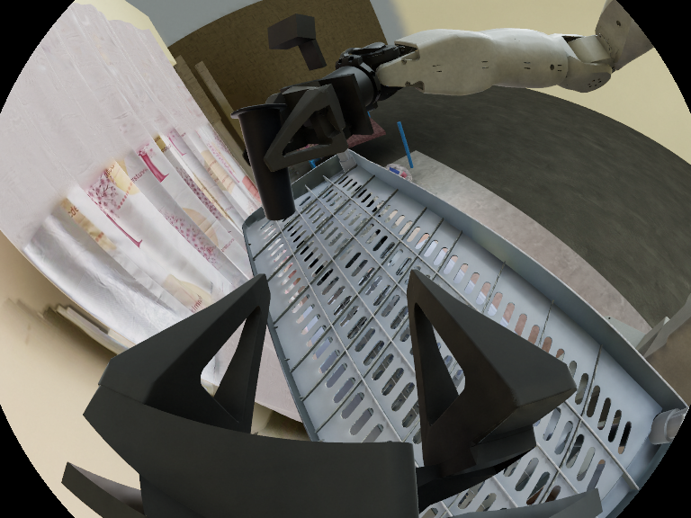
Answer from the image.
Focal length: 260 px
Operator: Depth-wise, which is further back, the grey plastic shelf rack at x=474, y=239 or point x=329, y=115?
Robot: the grey plastic shelf rack at x=474, y=239
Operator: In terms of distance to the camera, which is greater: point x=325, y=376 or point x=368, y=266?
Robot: point x=368, y=266
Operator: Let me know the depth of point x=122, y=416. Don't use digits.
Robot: thirty-one millimetres
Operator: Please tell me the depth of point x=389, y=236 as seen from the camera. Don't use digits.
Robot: three hundred thirty-six millimetres
